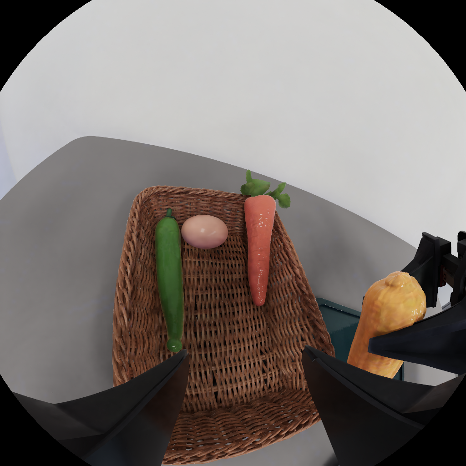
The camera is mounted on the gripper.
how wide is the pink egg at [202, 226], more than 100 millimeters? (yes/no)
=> No
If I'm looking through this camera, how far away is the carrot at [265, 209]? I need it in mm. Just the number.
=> 227
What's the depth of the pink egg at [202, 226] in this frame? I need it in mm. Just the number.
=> 218
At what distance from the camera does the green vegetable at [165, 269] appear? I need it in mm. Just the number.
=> 183
